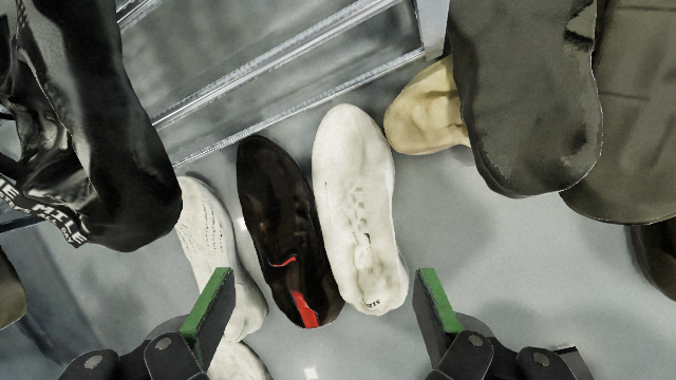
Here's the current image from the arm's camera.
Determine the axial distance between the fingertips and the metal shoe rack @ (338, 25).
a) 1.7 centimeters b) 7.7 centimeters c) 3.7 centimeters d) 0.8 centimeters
c) 3.7 centimeters
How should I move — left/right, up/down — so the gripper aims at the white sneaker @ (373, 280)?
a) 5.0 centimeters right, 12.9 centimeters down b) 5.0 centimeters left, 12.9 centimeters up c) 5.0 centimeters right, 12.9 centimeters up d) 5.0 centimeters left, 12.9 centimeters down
a) 5.0 centimeters right, 12.9 centimeters down
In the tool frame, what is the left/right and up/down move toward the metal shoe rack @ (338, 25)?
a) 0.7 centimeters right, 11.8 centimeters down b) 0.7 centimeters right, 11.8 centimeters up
b) 0.7 centimeters right, 11.8 centimeters up
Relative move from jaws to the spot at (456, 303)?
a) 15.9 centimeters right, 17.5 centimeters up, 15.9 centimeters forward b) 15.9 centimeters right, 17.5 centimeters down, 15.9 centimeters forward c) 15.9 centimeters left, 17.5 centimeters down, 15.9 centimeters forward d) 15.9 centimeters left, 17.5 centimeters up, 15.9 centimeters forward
b) 15.9 centimeters right, 17.5 centimeters down, 15.9 centimeters forward
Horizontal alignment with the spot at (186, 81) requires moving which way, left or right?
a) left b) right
a) left
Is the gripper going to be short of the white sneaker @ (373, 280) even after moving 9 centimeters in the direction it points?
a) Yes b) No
a) Yes
